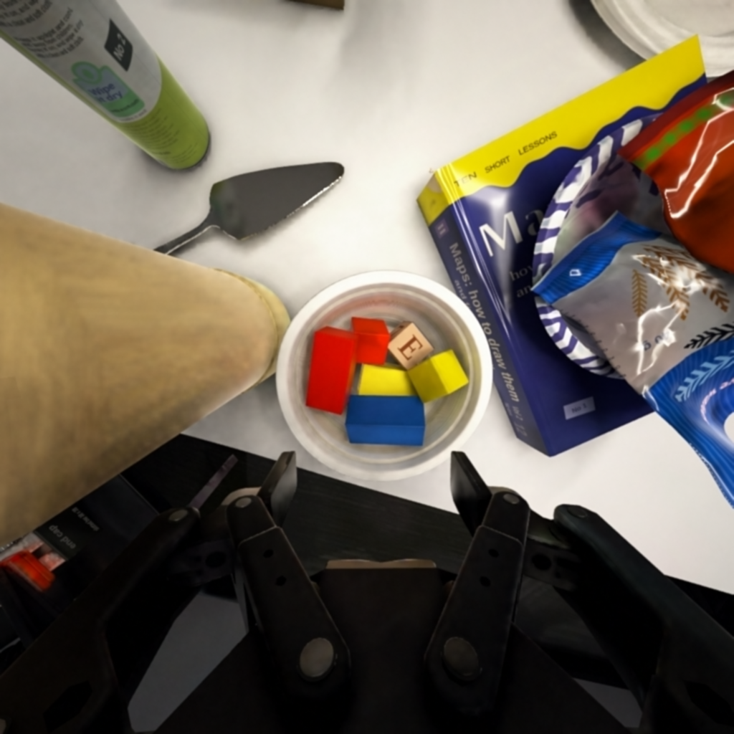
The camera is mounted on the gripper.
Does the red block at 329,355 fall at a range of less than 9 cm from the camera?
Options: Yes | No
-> No
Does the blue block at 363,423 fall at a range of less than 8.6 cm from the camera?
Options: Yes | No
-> No
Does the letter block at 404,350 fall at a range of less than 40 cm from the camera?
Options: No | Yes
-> Yes
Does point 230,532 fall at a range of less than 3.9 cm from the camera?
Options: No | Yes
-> No
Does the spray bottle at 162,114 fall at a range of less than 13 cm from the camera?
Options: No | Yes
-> No
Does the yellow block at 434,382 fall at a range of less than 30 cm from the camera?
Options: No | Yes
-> Yes
